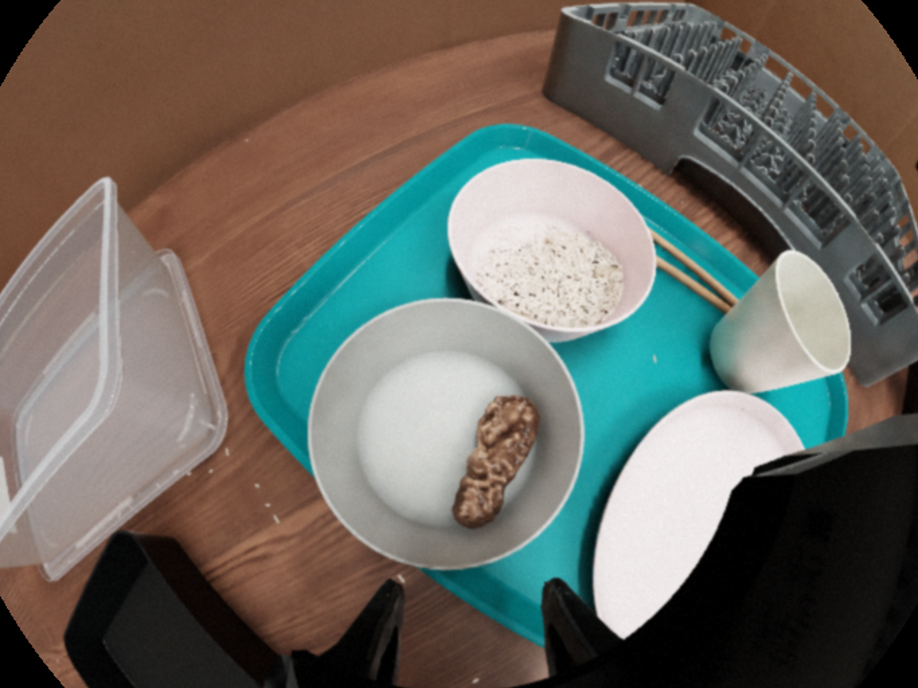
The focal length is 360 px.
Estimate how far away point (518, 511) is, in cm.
15.7
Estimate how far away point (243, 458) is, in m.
0.19
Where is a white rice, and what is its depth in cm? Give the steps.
Location: (577, 272)
Edges: (480, 263), (623, 290)
Size in the image = sqrt((623 - 480)^2 + (290 - 263)^2) = 146 px
Real size: about 9.1 cm
Distance from the camera = focal length * real size / size in the image = 360 * 9.1 / 146 = 22.4 cm
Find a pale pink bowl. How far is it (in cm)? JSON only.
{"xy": [514, 206], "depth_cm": 23.3}
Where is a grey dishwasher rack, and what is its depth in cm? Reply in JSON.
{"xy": [859, 246], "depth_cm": 15.7}
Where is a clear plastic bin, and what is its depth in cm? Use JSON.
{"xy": [101, 417], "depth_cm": 9.3}
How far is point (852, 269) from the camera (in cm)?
17.2
